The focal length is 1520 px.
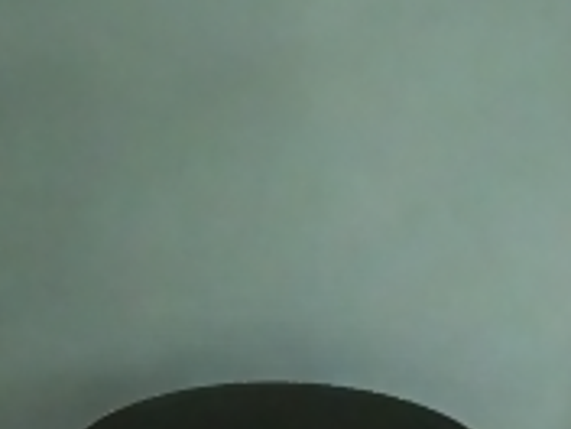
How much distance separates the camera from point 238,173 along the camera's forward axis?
206mm

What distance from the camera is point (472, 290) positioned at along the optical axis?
218 mm

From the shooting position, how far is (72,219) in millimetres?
203

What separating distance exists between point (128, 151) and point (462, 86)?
0.046m

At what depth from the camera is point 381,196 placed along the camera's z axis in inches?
8.31

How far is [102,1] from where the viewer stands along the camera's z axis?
196 mm

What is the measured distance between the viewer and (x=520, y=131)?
0.696ft

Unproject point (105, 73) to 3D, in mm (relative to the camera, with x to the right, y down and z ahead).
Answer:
(-24, -19, 199)

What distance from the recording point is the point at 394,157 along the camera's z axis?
21.0 cm

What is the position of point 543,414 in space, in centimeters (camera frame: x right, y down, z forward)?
(3.7, 2.9, 22.5)

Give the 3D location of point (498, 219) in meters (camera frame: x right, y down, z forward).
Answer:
(0.030, 0.001, 0.215)

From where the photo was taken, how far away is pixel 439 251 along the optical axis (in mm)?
215

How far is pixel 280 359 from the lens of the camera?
0.215 metres
